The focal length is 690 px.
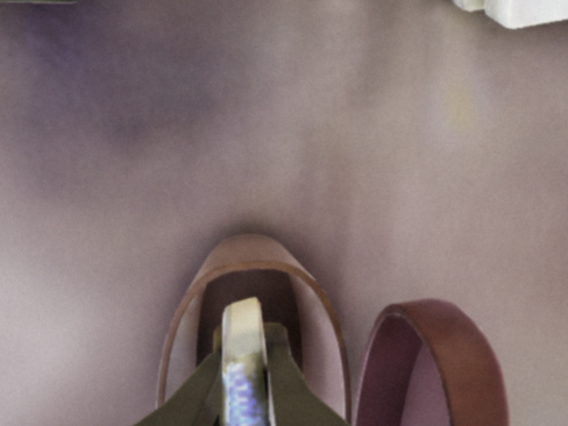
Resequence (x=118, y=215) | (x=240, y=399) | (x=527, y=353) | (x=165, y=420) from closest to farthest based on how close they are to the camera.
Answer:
(x=165, y=420) → (x=240, y=399) → (x=118, y=215) → (x=527, y=353)

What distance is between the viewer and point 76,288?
18.1 centimetres

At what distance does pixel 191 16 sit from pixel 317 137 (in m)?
0.04

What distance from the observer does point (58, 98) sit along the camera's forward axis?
0.16 m

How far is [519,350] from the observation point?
210mm

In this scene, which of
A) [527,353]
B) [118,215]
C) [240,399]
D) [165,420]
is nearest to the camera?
[165,420]

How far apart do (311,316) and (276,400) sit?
5.8 centimetres

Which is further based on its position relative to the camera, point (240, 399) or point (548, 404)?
point (548, 404)

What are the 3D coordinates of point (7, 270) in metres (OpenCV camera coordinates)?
(-0.070, 0.015, 0.176)

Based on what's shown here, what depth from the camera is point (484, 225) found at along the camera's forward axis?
0.19m

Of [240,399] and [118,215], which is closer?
[240,399]

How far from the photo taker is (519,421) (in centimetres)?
22.5

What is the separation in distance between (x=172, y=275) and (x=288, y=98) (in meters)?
0.06

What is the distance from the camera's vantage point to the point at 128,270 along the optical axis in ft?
0.59

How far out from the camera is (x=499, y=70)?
16.5 centimetres

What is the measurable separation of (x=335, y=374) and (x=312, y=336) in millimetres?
13

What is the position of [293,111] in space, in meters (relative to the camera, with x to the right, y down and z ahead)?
(0.002, -0.024, 0.164)

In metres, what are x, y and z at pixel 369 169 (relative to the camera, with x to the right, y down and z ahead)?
(0.021, -0.011, 0.174)

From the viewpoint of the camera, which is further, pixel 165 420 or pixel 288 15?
pixel 288 15

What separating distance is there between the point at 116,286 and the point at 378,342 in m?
0.07

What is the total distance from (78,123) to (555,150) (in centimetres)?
11.8

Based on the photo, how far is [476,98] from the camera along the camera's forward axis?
16.7 cm

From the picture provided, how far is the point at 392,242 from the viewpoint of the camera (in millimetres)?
185
